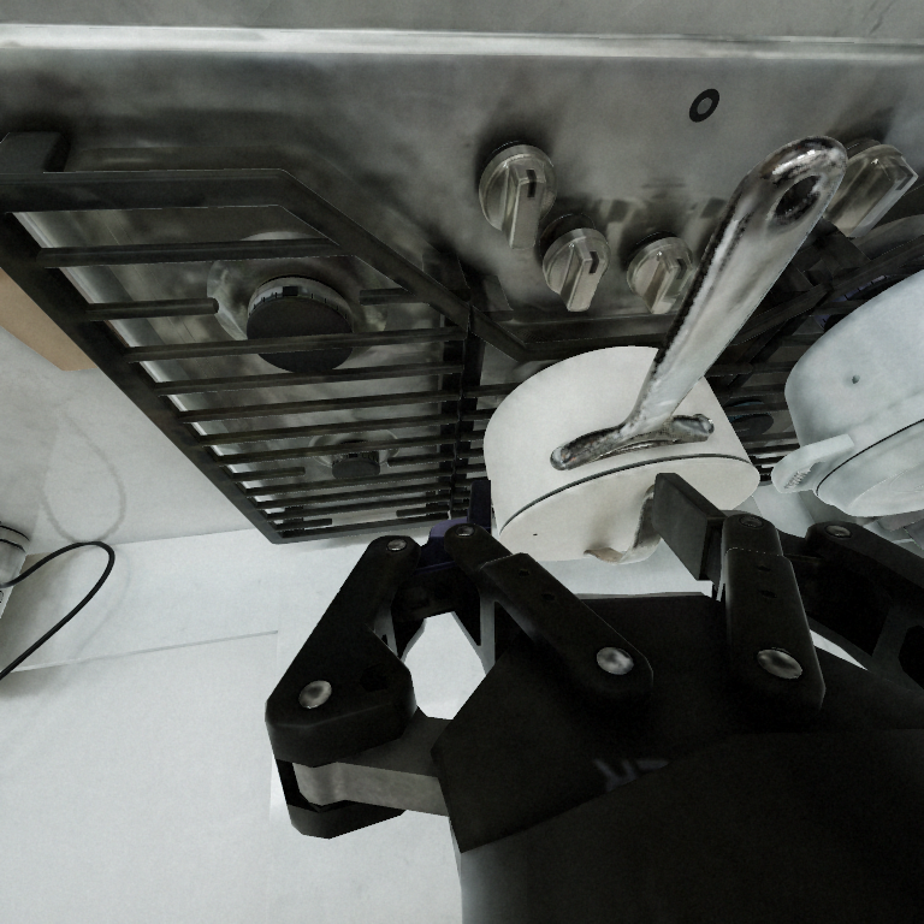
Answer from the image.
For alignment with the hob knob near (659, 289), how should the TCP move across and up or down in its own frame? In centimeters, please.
right: 9.0 cm / up: 7.4 cm

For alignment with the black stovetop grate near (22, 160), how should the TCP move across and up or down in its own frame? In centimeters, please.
left: 23.9 cm / up: 12.7 cm

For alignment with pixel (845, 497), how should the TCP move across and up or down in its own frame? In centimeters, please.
right: 26.6 cm / down: 8.4 cm

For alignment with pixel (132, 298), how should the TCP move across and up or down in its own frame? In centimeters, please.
left: 26.5 cm / up: 6.8 cm

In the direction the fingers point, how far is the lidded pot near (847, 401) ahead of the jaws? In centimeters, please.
18.1 cm

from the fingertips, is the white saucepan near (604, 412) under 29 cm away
yes

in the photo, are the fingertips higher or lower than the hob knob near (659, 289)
lower

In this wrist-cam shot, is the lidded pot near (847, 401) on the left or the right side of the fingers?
right

